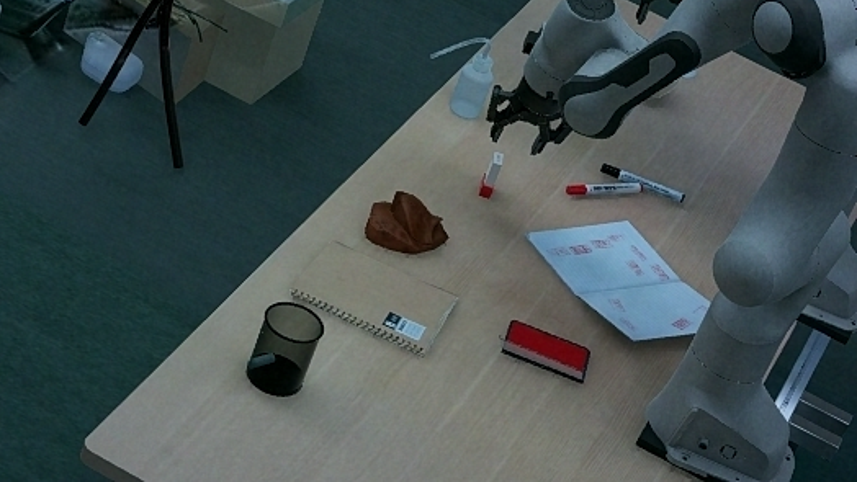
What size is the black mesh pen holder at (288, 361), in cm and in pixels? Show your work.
True span ≈ 12.9 cm
Opposite edges: (270, 395), (300, 304)
Span in pixels = √((300 - 270)² + (395 - 304)²) = 96 px
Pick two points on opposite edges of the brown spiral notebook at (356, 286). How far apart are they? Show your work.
True span ≈ 21.2 cm
Opposite edges: (309, 264), (441, 326)
Span in pixels = √((441 - 309)² + (326 - 264)²) = 146 px
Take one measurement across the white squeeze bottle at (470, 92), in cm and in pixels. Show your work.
True span ≈ 8.6 cm
Opposite edges: (460, 117), (479, 71)
Span in pixels = √((479 - 460)² + (117 - 71)²) = 50 px
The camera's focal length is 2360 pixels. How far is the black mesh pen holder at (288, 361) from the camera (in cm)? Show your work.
Depth = focal length × true span / span in pixels = 2360 × 12.9 / 96 = 317.1 cm
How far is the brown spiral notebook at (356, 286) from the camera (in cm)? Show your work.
Depth = focal length × true span / span in pixels = 2360 × 21.2 / 146 = 342.7 cm
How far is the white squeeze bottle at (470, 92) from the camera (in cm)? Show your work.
Depth = focal length × true span / span in pixels = 2360 × 8.6 / 50 = 405.9 cm
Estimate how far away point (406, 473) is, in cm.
313.5
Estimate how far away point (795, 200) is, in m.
3.102
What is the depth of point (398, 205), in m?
3.560
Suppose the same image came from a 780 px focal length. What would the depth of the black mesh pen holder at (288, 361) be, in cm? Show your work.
Depth = focal length × true span / span in pixels = 780 × 12.9 / 96 = 104.8 cm
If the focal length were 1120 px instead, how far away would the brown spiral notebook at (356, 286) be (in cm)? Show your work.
Depth = focal length × true span / span in pixels = 1120 × 21.2 / 146 = 162.6 cm
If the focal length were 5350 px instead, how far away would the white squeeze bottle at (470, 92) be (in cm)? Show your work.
Depth = focal length × true span / span in pixels = 5350 × 8.6 / 50 = 920.2 cm
